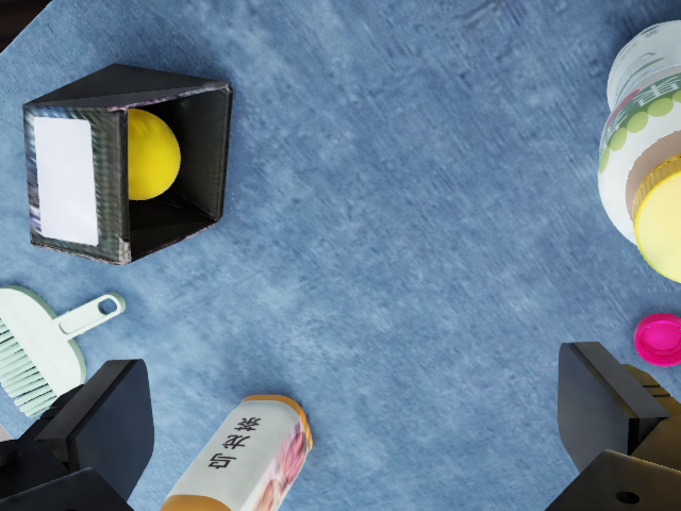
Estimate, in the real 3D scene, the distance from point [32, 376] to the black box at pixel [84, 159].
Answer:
I get 0.335 metres.
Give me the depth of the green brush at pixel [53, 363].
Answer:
I'd estimate 0.648 metres.
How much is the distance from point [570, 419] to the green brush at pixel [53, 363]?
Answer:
Roughly 0.600 metres.
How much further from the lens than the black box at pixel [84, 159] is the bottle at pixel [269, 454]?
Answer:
About 0.108 metres further away.
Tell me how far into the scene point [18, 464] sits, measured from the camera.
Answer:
About 0.100 metres.
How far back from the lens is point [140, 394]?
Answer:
Close to 0.142 metres.
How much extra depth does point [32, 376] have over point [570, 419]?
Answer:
by 0.527 metres
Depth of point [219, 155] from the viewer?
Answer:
About 0.499 metres.
